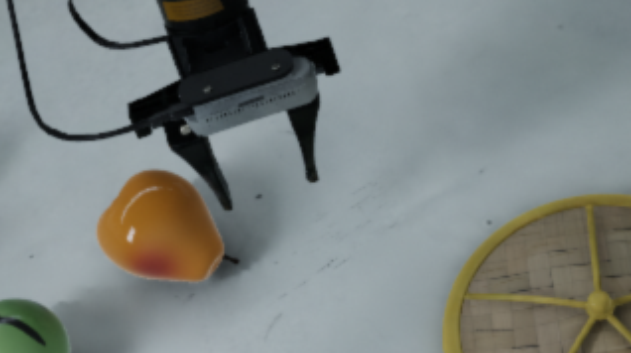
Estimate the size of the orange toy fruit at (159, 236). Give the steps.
True span ~ 8.3 cm
Edges: (127, 180), (185, 281)
Span in the image = sqrt((185 - 127)**2 + (281 - 180)**2) = 116 px
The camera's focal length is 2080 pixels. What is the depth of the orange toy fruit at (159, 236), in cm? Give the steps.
Distance from the camera = focal length * true span / span in the image = 2080 * 8.3 / 116 = 148.8 cm
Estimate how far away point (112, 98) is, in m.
1.634
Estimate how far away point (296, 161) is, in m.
1.576
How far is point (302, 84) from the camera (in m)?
1.310
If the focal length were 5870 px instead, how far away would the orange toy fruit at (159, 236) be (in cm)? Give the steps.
Distance from the camera = focal length * true span / span in the image = 5870 * 8.3 / 116 = 420.0 cm
